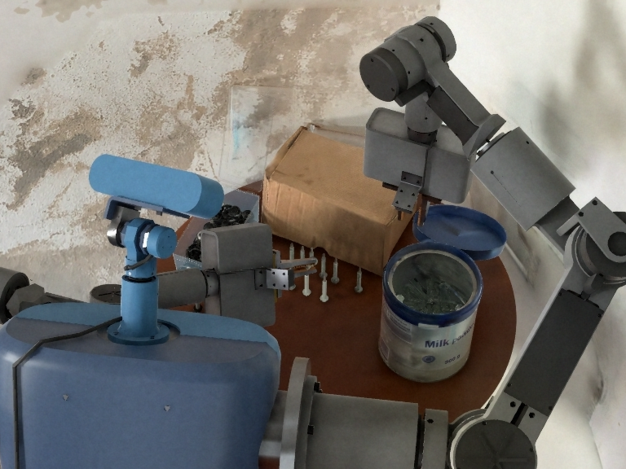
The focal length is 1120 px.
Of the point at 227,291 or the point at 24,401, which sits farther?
the point at 227,291

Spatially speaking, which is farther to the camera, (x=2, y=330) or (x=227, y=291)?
(x=227, y=291)

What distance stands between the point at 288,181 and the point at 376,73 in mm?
510

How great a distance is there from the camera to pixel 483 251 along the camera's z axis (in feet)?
5.222

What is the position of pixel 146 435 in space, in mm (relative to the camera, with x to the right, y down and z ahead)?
(-172, 207, 1155)

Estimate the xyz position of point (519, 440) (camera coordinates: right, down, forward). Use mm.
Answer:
(207, 206, 1132)

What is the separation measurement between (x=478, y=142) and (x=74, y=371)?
1.647 ft

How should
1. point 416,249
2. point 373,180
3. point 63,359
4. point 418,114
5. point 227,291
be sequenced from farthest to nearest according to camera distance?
1. point 373,180
2. point 416,249
3. point 227,291
4. point 418,114
5. point 63,359

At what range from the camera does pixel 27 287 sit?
4.707 feet

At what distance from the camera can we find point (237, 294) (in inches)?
57.64

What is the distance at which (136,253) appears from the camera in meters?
1.184

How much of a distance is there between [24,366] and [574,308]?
0.566 metres

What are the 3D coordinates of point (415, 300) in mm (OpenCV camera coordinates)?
(146, 95, 1612)

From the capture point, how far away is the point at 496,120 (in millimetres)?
1235

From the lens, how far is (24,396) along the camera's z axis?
1.166 metres

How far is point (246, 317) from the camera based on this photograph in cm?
147.7

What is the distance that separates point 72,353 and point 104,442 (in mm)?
99

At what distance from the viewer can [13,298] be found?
1408 millimetres

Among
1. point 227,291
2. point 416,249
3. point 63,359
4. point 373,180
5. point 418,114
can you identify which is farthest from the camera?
point 373,180

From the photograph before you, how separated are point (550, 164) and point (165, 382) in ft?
1.554

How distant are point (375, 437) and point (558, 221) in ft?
1.008

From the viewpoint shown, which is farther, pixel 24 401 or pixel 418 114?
pixel 418 114

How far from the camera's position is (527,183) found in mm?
1211
